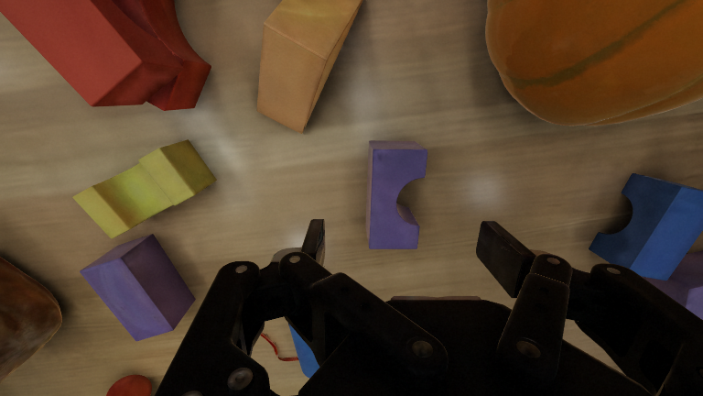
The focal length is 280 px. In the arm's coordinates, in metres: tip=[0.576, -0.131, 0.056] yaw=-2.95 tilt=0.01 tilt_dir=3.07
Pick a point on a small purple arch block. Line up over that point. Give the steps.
Small purple arch block: at (383, 168)
Where the gripper would land: (388, 203)
Gap right in the picture: about -0.005 m
Gap up in the picture: about 0.025 m
Picture right, in the arm's axes = (cos(yaw), sin(yaw)) = (cos(-2.95), sin(-2.95)) = (-0.982, -0.190)
Picture up, in the arm's axes = (-sin(yaw), cos(yaw)) = (0.190, -0.982)
Move = gap right * picture right + gap up * picture up = -0.005 * (-0.982, -0.190) + 0.025 * (0.190, -0.982) = (0.010, -0.024) m
Target = tip + move = (0.576, -0.131) + (0.010, -0.024) = (0.586, -0.155) m
Length of the move = sqrt(0.010^2 + (-0.024)^2) = 0.026 m
Lined up before the move (within 0.02 m)? 0.026 >= 0.02, so no
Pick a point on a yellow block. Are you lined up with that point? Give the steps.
Yellow block: at (180, 173)
Where the gripper would land: (388, 203)
Gap right in the picture: about -0.143 m
Gap up in the picture: about 0.020 m
Picture right, in the arm's axes = (cos(yaw), sin(yaw)) = (cos(-2.95), sin(-2.95)) = (-0.982, -0.190)
Picture up, in the arm's axes = (-sin(yaw), cos(yaw)) = (0.190, -0.982)
Move = gap right * picture right + gap up * picture up = -0.143 * (-0.982, -0.190) + 0.020 * (0.190, -0.982) = (0.144, 0.008) m
Target = tip + move = (0.576, -0.131) + (0.144, 0.008) = (0.720, -0.123) m
Length of the move = sqrt(0.144^2 + 0.008^2) = 0.144 m
Lined up (within 0.02 m)? 0.144 >= 0.02, so no
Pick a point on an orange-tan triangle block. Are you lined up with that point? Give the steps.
Orange-tan triangle block: at (293, 75)
Where the gripper would land: (388, 203)
Gap right in the picture: about -0.062 m
Gap up in the picture: about 0.082 m
Picture right, in the arm's axes = (cos(yaw), sin(yaw)) = (cos(-2.95), sin(-2.95)) = (-0.982, -0.190)
Picture up, in the arm's axes = (-sin(yaw), cos(yaw)) = (0.190, -0.982)
Move = gap right * picture right + gap up * picture up = -0.062 * (-0.982, -0.190) + 0.082 * (0.190, -0.982) = (0.076, -0.069) m
Target = tip + move = (0.576, -0.131) + (0.076, -0.069) = (0.652, -0.200) m
Length of the move = sqrt(0.076^2 + (-0.069)^2) = 0.103 m
Lined up (within 0.02 m)? 0.103 >= 0.02, so no
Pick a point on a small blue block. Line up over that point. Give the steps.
Small blue block: at (652, 236)
Where the gripper would land: (388, 203)
Gap right in the picture: about 0.204 m
Gap up in the picture: about -0.027 m
Picture right, in the arm's axes = (cos(yaw), sin(yaw)) = (cos(-2.95), sin(-2.95)) = (-0.982, -0.190)
Picture up, in the arm's axes = (-sin(yaw), cos(yaw)) = (0.190, -0.982)
Move = gap right * picture right + gap up * picture up = 0.204 * (-0.982, -0.190) + (-0.027) * (0.190, -0.982) = (-0.205, -0.012) m
Target = tip + move = (0.576, -0.131) + (-0.205, -0.012) = (0.371, -0.143) m
Length of the move = sqrt((-0.205)^2 + (-0.012)^2) = 0.205 m
Lined up before the move (within 0.02 m)? 0.205 >= 0.02, so no
